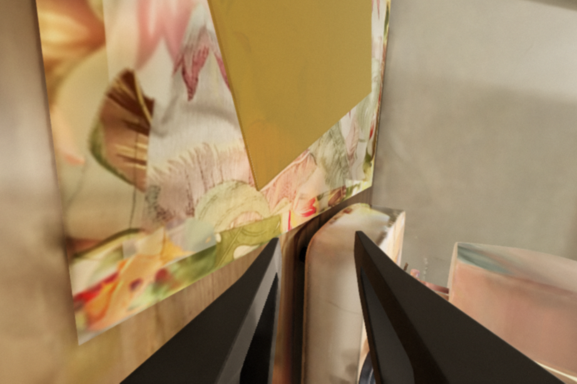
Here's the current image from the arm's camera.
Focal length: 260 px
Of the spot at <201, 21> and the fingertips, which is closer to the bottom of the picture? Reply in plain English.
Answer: The fingertips are nearer the bottom of the picture than the spot at <201, 21>.
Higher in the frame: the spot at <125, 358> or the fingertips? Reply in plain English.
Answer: The fingertips are higher in the frame.
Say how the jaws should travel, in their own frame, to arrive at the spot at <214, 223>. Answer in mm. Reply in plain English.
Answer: The TCP reaches the spot at <214, 223> after a tool-frame translation of 62 mm to the left, 21 mm down and 39 mm forward.
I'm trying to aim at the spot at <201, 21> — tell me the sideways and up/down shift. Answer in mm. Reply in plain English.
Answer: Getting the TCP in line with the spot at <201, 21> takes 60 mm to the left and 86 mm up.
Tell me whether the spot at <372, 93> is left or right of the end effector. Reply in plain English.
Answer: In the photo, the spot at <372, 93> is found to the right of the gripper.
